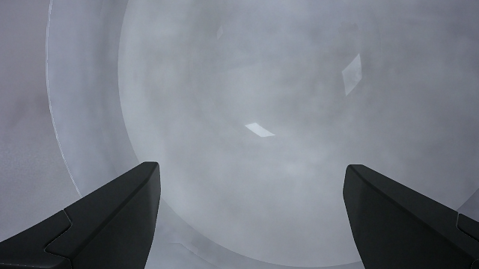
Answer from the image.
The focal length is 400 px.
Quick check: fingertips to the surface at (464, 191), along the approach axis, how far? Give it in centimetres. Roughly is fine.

About 7cm along the axis.

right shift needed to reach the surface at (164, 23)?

Nope

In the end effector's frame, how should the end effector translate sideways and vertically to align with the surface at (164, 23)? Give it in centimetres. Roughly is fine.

It's 4cm to the left and 3cm up in the gripper's frame.

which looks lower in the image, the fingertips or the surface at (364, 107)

In the image, the fingertips appear lower than the surface at (364, 107).

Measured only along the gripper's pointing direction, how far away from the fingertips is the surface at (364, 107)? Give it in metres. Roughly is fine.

Estimated 0.15m.

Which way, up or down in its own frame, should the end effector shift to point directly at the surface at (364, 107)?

Move down.

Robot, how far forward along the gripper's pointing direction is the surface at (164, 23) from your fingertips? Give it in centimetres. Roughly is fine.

Close to 12cm.

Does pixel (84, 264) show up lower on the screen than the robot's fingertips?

Yep.

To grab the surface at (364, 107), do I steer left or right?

Should be right.

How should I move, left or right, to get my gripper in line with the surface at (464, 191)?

Right.

